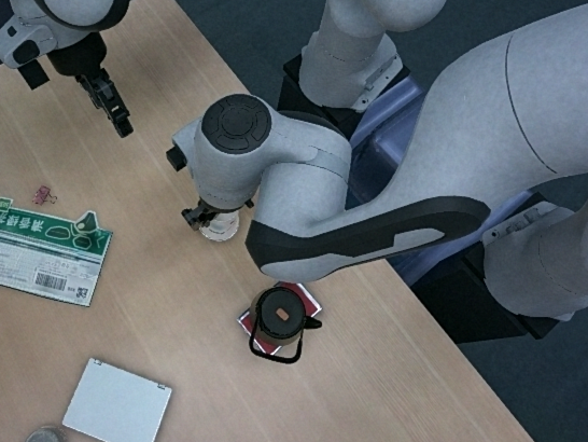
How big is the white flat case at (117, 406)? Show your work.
Real size ≈ 14.1 cm
Endpoints: (76, 390), (160, 423)
Size in pixels = sqrt((160 - 76)^2 + (423 - 390)^2) = 90 px
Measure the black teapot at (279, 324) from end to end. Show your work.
Real size ≈ 11.3 cm
Endpoints: (258, 355), (299, 295)
Size in pixels = sqrt((299 - 258)^2 + (355 - 295)^2) = 73 px
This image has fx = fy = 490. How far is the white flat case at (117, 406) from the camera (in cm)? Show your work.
Depth = focal length * real size / size in pixels = 490 * 14.1 / 90 = 76.8 cm
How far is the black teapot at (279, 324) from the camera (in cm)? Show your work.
Depth = focal length * real size / size in pixels = 490 * 11.3 / 73 = 75.8 cm
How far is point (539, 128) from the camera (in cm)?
30.7
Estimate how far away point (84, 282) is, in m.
0.840
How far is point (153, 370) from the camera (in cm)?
79.0
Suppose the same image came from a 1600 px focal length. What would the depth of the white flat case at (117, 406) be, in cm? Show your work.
Depth = focal length * real size / size in pixels = 1600 * 14.1 / 90 = 250.7 cm
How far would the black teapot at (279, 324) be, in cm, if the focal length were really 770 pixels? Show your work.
Depth = focal length * real size / size in pixels = 770 * 11.3 / 73 = 119.2 cm
